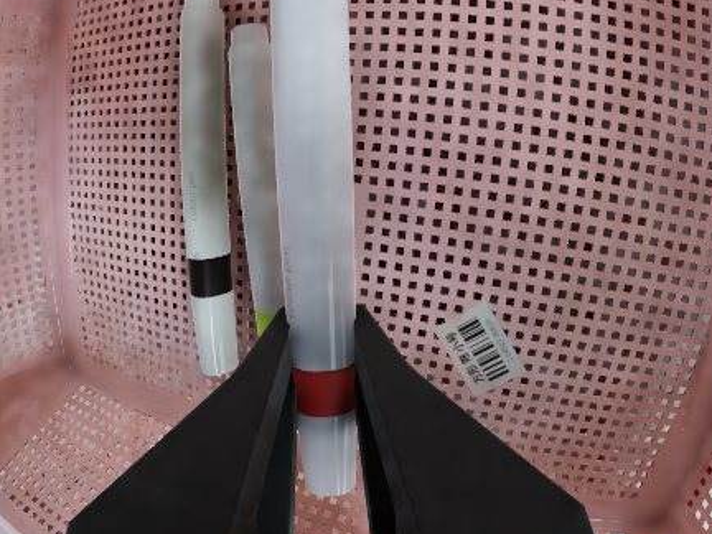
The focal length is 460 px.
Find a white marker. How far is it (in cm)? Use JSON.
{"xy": [322, 429], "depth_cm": 10.3}
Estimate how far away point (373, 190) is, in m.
0.133
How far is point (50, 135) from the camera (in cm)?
17.2
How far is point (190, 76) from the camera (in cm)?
12.6
